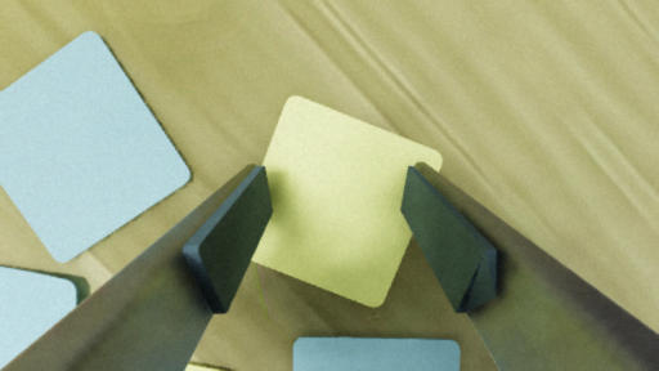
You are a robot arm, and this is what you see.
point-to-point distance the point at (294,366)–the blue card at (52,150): 149 mm.
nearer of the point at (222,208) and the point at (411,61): The point at (222,208).
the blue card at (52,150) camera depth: 89 mm.
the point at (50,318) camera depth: 92 mm.
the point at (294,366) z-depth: 93 mm.
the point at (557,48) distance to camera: 86 mm.
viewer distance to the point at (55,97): 88 mm.
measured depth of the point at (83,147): 89 mm.
